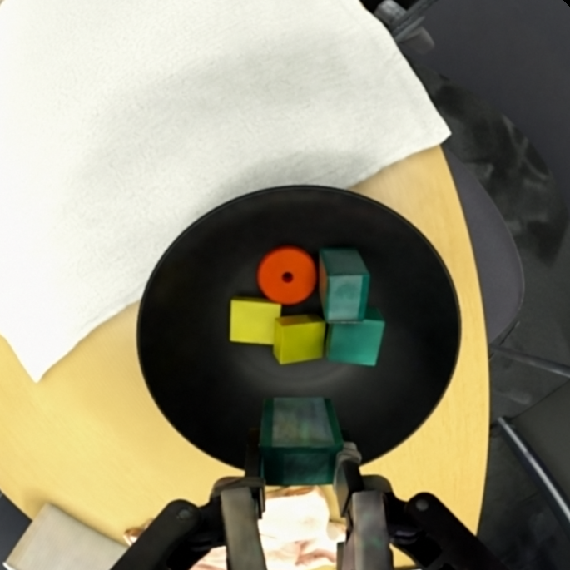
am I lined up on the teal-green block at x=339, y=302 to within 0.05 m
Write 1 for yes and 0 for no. 0
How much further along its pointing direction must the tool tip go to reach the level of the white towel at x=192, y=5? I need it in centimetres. about 9 cm
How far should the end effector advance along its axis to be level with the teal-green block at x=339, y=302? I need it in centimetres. about 5 cm
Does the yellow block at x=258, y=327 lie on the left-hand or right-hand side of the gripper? left
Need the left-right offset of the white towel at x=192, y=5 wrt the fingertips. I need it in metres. 0.07 m to the left
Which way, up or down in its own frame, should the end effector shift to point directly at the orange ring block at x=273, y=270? up
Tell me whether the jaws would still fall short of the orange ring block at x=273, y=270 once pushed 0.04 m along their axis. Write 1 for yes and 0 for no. 1
